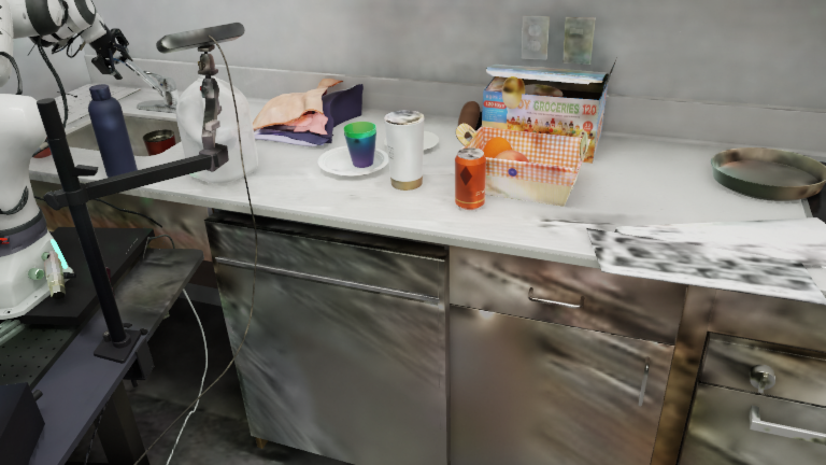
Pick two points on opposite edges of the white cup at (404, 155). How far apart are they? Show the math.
Real size ≈ 7.6 cm
Endpoints: (388, 155), (422, 155)
Size in the image = 422 - 388 = 34 px
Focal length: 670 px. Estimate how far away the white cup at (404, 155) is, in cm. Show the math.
Depth = focal length × real size / size in the image = 670 × 7.6 / 34 = 149.8 cm
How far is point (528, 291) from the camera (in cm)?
137.4
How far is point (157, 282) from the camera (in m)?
1.462
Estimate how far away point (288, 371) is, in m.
1.724
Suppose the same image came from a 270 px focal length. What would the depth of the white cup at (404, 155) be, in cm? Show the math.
Depth = focal length × real size / size in the image = 270 × 7.6 / 34 = 60.4 cm
